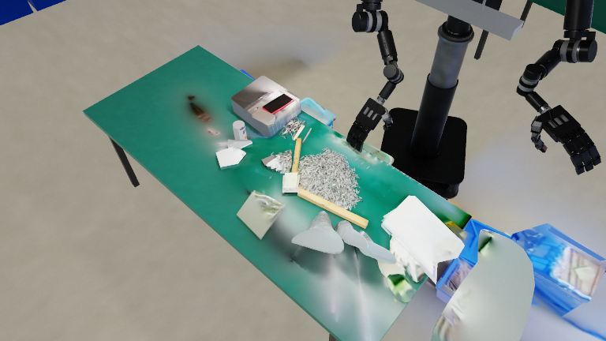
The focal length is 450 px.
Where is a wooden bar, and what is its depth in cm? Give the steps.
Location: (342, 214)
Endpoints: (299, 191), (367, 224)
Apparent size = sqrt((367 - 299)^2 + (224 - 191)^2) = 76 px
Physical size ≈ 37.7 cm
Depth = focal length * physical size / apparent size = 450 * 37.7 / 76 = 223.2 cm
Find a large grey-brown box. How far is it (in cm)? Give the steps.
Location: (242, 102)
Endpoints: (250, 124), (281, 86)
Apparent size = sqrt((281 - 250)^2 + (124 - 86)^2) = 49 px
Physical size ≈ 29.7 cm
Depth = focal length * physical size / apparent size = 450 * 29.7 / 49 = 272.8 cm
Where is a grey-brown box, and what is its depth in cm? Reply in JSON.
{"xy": [262, 115], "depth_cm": 247.4}
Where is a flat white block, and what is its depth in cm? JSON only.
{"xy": [236, 155], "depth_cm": 242.5}
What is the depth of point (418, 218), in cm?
216.5
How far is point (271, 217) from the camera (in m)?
2.188
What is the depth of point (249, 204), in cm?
224.0
